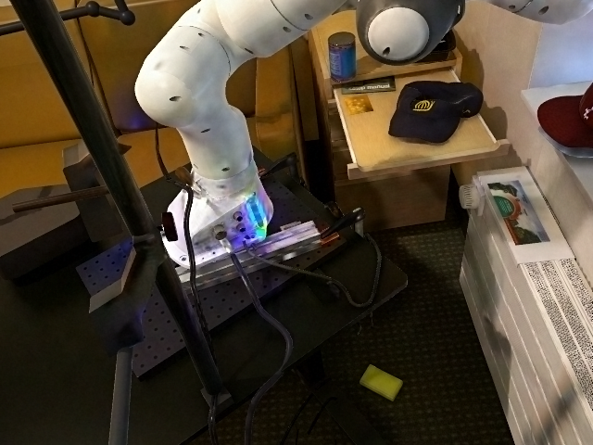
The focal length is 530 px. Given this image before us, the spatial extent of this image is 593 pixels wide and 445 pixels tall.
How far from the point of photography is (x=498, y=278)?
50.41 inches

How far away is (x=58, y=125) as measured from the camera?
6.426ft

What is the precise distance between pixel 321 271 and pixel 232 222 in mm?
201

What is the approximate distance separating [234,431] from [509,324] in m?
0.854

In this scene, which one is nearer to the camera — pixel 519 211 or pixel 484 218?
pixel 519 211

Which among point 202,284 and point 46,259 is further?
point 46,259

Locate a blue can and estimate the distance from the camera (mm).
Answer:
(338,49), 1419 mm

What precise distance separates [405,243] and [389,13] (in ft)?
4.926

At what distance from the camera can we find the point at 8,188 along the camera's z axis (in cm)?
178.1

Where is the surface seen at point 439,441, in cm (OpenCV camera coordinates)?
(40.5, 61.9, 150.2)

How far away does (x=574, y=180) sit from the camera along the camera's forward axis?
1.081 metres

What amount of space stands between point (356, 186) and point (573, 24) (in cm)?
80.4

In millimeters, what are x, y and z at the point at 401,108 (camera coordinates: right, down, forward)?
(272, -293, 1373)

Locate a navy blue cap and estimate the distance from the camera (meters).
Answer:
(441, 101), 1.323 meters

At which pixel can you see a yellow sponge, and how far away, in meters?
(373, 379), 1.627 meters

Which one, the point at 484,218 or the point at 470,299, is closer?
the point at 484,218

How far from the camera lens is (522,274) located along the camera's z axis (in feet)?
3.717

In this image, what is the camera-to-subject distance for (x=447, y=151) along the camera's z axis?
1.291m

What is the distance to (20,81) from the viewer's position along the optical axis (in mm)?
1872

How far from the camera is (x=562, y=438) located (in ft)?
3.351
